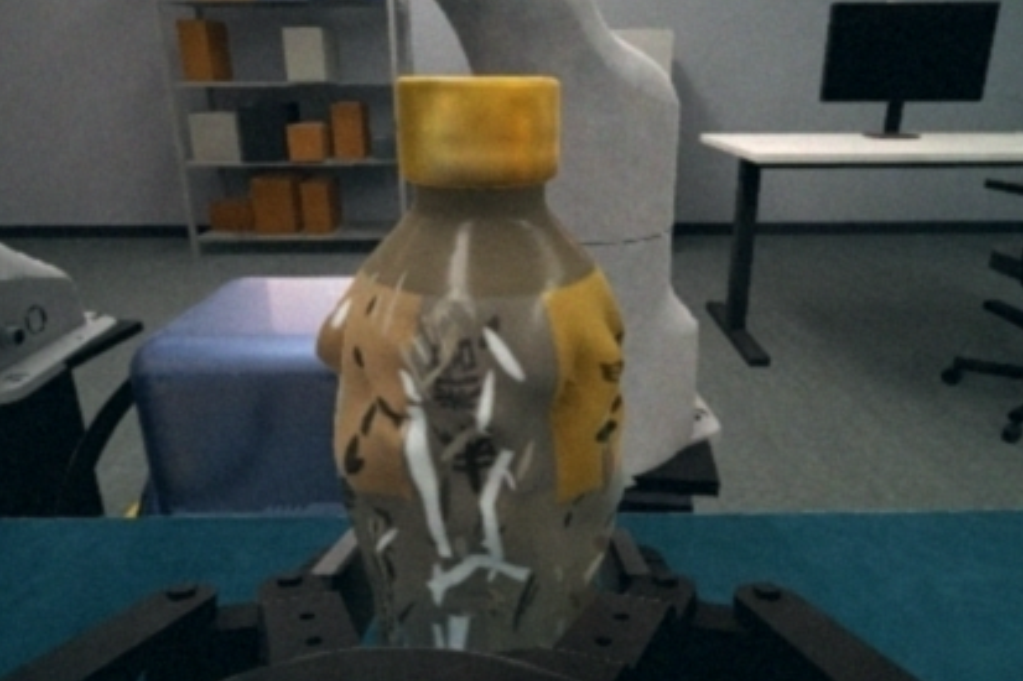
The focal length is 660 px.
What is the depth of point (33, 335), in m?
0.53
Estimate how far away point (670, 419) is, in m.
0.39
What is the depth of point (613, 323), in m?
0.13
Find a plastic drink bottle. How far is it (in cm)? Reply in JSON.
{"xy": [461, 434], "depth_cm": 11.3}
